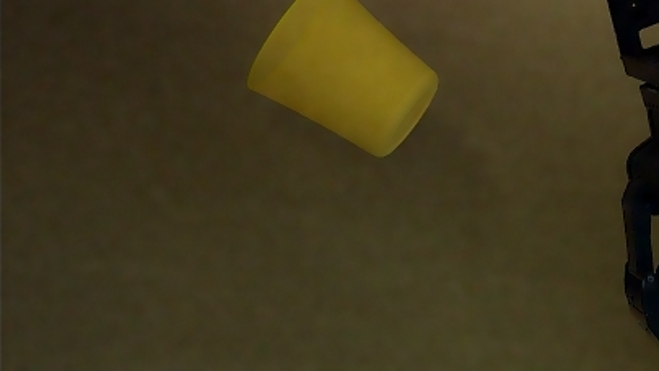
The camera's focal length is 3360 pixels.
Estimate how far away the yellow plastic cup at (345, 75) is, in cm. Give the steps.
Actual span ≈ 6.3 cm
Opposite edges: (312, 120), (382, 26)
Span in the image = √((382 − 312)² + (120 − 26)²) = 117 px
Depth = focal length × actual span ÷ span in the image = 3360 × 6.3 ÷ 117 = 180.9 cm
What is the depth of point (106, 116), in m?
1.85
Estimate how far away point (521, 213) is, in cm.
181.8
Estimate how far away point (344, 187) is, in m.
1.83
